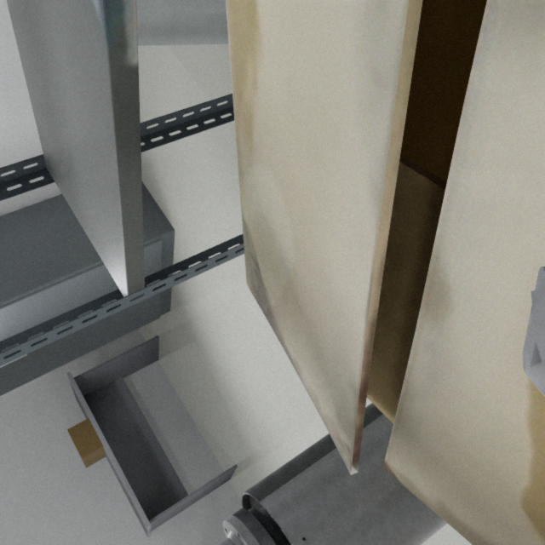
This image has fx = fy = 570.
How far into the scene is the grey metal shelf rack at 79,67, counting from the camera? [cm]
75.7

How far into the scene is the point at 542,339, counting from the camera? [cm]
6.9

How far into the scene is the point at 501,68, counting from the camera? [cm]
10.9

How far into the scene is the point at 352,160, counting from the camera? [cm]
14.0

